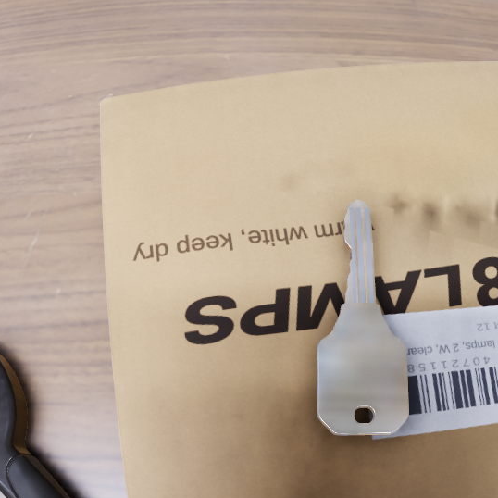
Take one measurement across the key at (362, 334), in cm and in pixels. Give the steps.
True span ≈ 6.5 cm
Endpoints: (362, 200), (362, 435)
Apparent span = 435 - 200 = 235 px
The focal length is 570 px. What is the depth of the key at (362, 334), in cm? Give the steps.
Depth = focal length * true span / apparent span = 570 * 6.5 / 235 = 15.8 cm
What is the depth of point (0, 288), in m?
0.240
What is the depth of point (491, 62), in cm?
18.5
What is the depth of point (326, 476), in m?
0.143
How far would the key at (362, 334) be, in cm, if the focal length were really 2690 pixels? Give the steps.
Depth = focal length * true span / apparent span = 2690 * 6.5 / 235 = 74.4 cm
